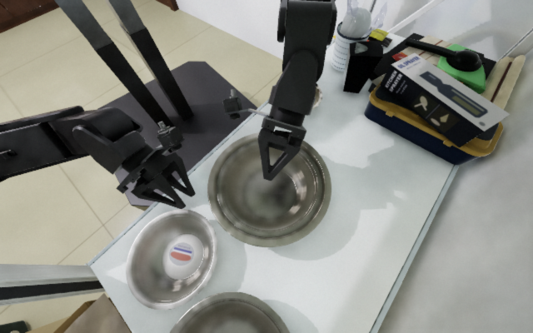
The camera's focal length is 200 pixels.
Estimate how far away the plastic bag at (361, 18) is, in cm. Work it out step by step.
Real size ~ 10.5 cm
Edge pixels: (343, 18), (383, 20)
Size in the image = sqrt((383 - 343)**2 + (20 - 18)**2) = 40 px
Depth = focal length * real size / size in the image = 200 * 10.5 / 40 = 52.5 cm
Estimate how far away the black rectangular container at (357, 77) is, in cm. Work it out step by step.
Real size ~ 7.8 cm
Edge pixels: (345, 63), (375, 68)
Size in the image = sqrt((375 - 345)**2 + (68 - 63)**2) = 30 px
Depth = focal length * real size / size in the image = 200 * 7.8 / 30 = 52.0 cm
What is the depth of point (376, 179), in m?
0.47
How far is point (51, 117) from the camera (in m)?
0.30
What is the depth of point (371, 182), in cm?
46.5
